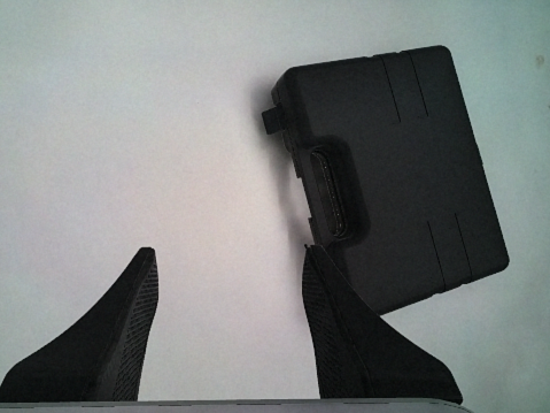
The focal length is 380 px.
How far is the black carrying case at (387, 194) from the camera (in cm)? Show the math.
Physical size ≈ 26.1 cm
Edge pixels: (348, 58), (419, 301)
Apparent size = √((419 - 348)² + (301 - 58)²) = 253 px
Distance = focal length × physical size / apparent size = 380 × 26.1 / 253 = 39.2 cm
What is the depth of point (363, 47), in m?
0.479
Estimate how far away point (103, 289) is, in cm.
37.5
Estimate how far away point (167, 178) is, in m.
0.401
